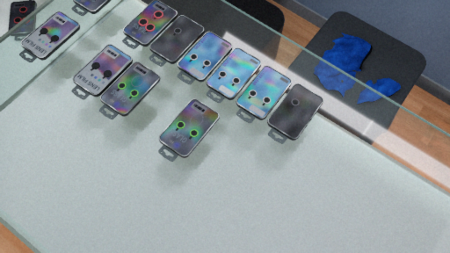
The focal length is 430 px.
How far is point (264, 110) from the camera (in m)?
0.685
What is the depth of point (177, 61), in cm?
72.7
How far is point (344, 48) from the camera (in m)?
1.313
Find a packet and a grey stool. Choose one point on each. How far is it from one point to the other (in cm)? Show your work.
Packet: at (178, 141), depth ≈ 65.5 cm
Grey stool: at (409, 61), depth ≈ 131.1 cm
Offset in the image plane ≈ 66.2 cm
Depth offset = 131.1 - 65.5 = 65.6 cm
Total distance = √(offset in the image plane² + depth offset²) = √(66.2² + 65.6²) = 93.2 cm
